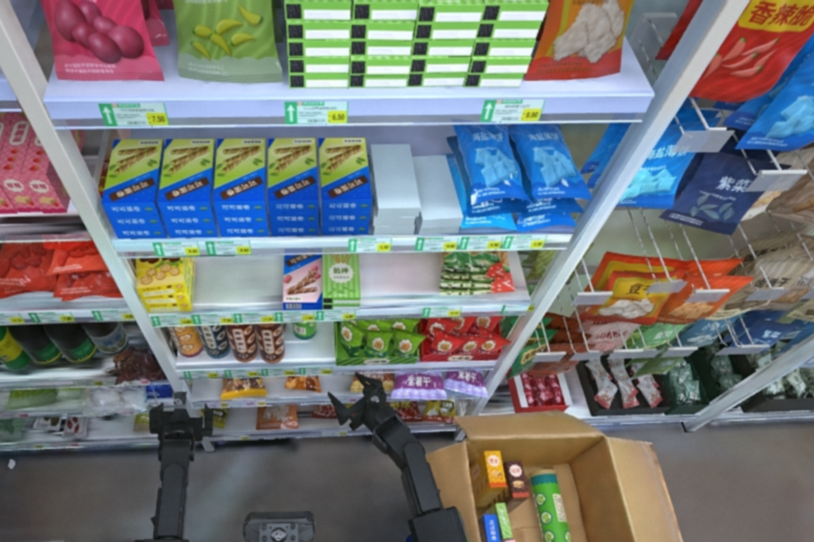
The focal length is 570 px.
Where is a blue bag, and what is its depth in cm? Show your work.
Pixel: (537, 155)
Edges: (526, 171), (570, 154)
Size in pixels = √((570 - 526)² + (171 - 154)²) = 47 px
True size ≈ 8.7 cm
Depth = focal length · true size / size in pixels = 570 · 8.7 / 47 = 105.5 cm
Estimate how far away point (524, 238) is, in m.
1.065
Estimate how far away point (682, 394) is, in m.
1.952
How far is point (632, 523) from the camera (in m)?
1.289
